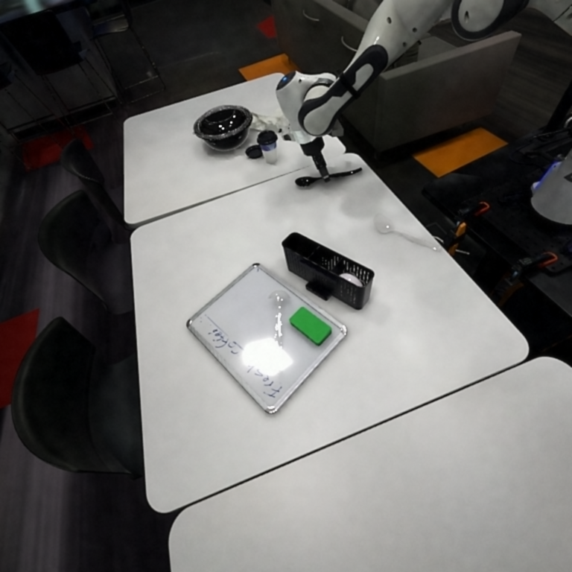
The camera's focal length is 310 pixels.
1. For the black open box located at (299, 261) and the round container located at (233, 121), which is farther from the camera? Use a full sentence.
Depth comparison of the black open box located at (299, 261) and the round container located at (233, 121): the farther is the round container.
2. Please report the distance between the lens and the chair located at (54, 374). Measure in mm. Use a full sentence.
The camera is separated from the chair located at (54, 374) by 858 mm.
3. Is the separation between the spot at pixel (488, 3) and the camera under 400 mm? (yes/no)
No.
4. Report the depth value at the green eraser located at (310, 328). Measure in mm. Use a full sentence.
The distance from the camera to the green eraser located at (310, 328) is 771 mm.
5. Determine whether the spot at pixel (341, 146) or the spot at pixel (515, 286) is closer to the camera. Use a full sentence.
For the spot at pixel (341, 146) versus the spot at pixel (515, 286), closer to the camera is the spot at pixel (515, 286).
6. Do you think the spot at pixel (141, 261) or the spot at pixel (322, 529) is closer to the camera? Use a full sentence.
When the spot at pixel (141, 261) and the spot at pixel (322, 529) are compared by distance to the camera, the closer is the spot at pixel (322, 529).
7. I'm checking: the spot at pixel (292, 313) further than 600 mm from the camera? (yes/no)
Yes.
